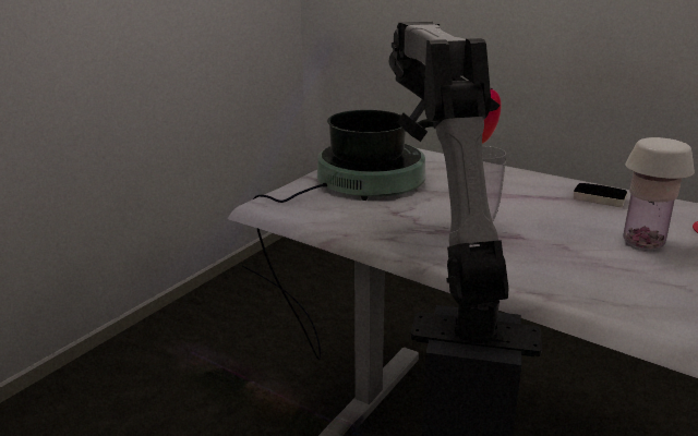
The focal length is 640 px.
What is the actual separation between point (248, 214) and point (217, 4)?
3.941 ft

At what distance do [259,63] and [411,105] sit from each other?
25.26 inches

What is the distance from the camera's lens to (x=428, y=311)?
7.872 feet

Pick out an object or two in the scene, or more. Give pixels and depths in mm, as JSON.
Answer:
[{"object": "black saucepan", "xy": [354, 129], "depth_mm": 1693}, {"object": "white bowl", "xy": [653, 152], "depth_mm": 1194}, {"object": "green electric cooker", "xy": [412, 162], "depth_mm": 1566}, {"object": "clear bottle", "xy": [649, 228], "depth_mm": 1252}]

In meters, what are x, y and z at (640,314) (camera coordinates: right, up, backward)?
(0.481, -0.159, -1.062)

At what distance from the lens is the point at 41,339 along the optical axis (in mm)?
2028

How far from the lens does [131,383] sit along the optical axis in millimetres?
2024

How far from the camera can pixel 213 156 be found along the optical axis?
2.501 meters

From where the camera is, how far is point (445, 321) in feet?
3.421

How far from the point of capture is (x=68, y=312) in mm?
2089

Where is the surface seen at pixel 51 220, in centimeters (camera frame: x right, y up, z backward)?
(-90.7, -0.8, -196.7)

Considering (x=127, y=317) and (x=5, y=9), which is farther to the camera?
(x=127, y=317)

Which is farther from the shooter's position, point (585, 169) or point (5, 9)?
point (585, 169)

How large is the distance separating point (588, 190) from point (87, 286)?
1582mm

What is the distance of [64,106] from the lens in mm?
1921

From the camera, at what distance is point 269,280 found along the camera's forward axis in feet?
8.499

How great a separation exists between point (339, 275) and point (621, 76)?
128.5 cm

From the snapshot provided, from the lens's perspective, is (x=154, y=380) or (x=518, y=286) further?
(x=154, y=380)
